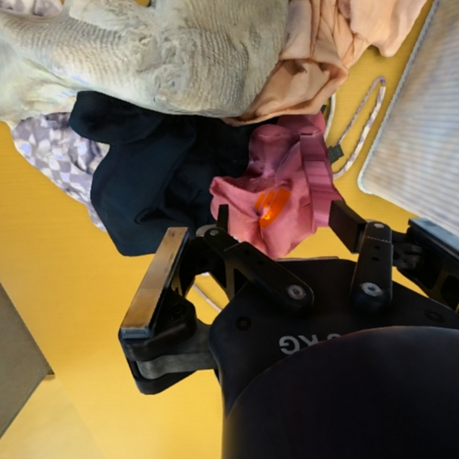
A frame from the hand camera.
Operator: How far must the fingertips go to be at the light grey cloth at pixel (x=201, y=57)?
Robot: 12.6 centimetres
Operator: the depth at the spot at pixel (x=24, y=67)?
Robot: 21.2 centimetres
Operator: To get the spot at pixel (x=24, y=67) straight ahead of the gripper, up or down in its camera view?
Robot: Up
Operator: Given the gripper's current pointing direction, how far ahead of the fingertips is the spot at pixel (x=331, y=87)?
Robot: 9.2 centimetres
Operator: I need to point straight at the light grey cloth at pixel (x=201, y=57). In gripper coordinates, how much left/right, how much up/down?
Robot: Left: 5.8 centimetres, up: 10.7 centimetres
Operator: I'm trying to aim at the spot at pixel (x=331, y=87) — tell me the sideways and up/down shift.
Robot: Right: 6.6 centimetres, up: 9.2 centimetres
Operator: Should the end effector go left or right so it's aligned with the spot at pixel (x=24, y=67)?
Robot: Left
